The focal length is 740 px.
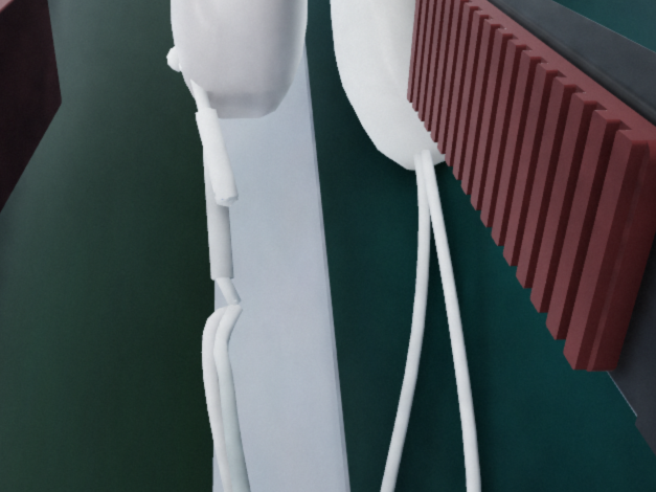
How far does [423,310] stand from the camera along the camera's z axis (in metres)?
0.189

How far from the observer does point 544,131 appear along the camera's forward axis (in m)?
0.071

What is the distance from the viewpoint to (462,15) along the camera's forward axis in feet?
0.307

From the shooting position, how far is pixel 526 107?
76 mm

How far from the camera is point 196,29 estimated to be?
0.149 meters

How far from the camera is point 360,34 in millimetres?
196

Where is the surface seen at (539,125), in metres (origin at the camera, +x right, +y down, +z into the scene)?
(0.020, -0.012, 0.073)

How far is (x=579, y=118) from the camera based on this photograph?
64 millimetres

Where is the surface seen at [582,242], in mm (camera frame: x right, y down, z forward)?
(21, 0, 65)

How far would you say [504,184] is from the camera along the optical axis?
0.082 metres

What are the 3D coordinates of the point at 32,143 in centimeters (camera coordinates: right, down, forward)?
(-4.2, -1.4, 10.0)

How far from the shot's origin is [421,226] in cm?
19.7
